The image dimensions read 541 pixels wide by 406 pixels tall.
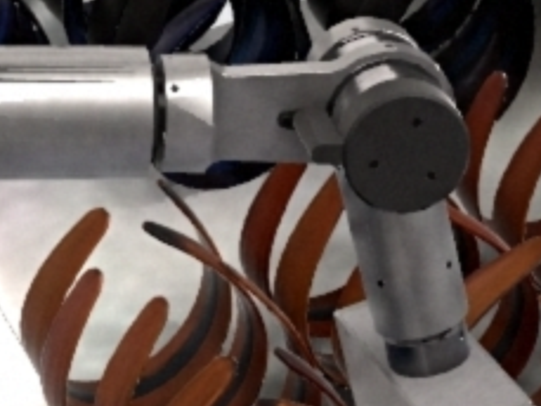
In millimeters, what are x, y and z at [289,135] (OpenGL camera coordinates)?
(8, 27, -1157)

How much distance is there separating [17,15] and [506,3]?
324mm

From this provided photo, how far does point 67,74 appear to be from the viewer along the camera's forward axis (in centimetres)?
112.2

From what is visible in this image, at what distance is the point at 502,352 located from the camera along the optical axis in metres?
1.67

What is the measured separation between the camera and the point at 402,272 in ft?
3.98

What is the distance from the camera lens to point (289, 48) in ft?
6.21

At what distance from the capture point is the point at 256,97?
45.23 inches

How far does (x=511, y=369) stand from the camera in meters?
1.66

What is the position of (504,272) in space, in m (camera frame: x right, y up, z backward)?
(0.126, -0.037, -1.560)

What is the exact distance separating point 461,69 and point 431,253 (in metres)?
0.71

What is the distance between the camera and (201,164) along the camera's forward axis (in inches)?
45.01

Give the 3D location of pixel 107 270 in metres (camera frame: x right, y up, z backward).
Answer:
(-0.101, -0.042, -1.797)

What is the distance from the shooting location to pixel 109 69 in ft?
3.70

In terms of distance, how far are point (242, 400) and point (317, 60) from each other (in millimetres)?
500

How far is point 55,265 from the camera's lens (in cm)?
162.0
